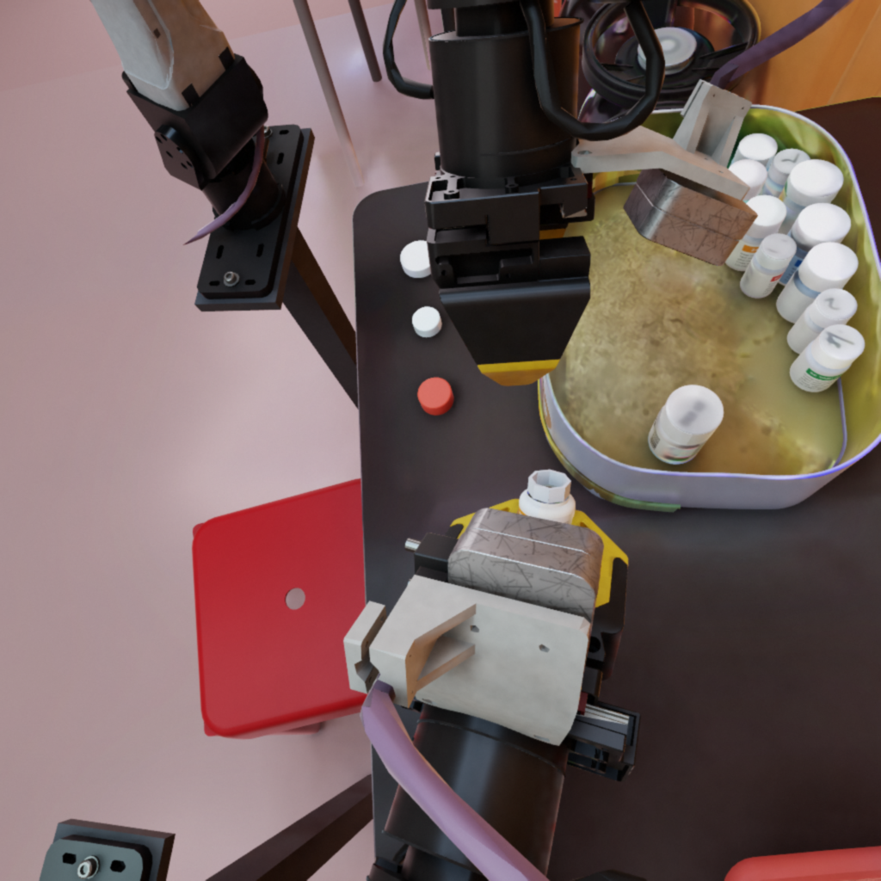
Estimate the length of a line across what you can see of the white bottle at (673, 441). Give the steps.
Actual size ≈ 3.6 cm
Edges: (652, 425), (693, 457)
Size in pixels = √((693 - 652)² + (457 - 425)²) = 52 px
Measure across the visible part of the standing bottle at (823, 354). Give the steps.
Actual size ≈ 3.0 cm
Edges: (811, 342), (843, 374)
Size in pixels = √((843 - 811)² + (374 - 342)²) = 45 px
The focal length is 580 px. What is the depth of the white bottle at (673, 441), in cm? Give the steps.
Distance from the camera = focal length · actual size / size in pixels = 580 · 3.6 / 52 = 40.2 cm
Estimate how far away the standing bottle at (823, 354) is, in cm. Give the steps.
Distance from the camera = focal length · actual size / size in pixels = 580 · 3.0 / 45 = 38.7 cm
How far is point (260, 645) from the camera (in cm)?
73.8
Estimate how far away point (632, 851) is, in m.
0.342
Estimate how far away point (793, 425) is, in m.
0.412
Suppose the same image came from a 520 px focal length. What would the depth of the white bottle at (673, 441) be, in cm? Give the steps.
Distance from the camera = focal length · actual size / size in pixels = 520 · 3.6 / 52 = 36.0 cm
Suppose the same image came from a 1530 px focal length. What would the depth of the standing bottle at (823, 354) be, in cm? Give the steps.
Distance from the camera = focal length · actual size / size in pixels = 1530 · 3.0 / 45 = 102.0 cm
